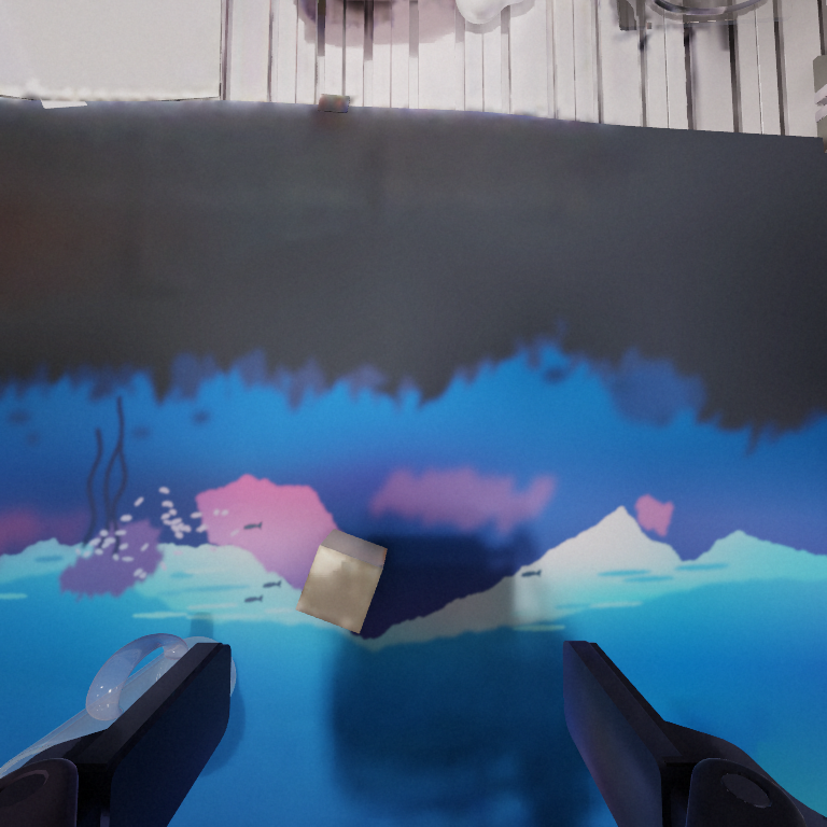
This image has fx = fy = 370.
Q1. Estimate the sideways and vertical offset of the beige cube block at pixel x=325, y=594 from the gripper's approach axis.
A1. 2.4 in left and 2.2 in down

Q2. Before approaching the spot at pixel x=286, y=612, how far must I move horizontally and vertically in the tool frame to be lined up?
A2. 4.2 in left and 3.6 in down

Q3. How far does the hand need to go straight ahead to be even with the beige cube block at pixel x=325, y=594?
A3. 6.7 in

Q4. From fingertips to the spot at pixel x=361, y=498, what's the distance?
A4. 8.9 in

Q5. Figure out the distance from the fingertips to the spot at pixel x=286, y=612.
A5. 10.3 in

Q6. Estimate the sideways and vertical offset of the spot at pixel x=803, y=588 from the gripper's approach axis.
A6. 13.8 in right and 2.9 in down

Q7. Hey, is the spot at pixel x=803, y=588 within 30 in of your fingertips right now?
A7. yes

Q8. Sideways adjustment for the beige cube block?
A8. 2.4 in left

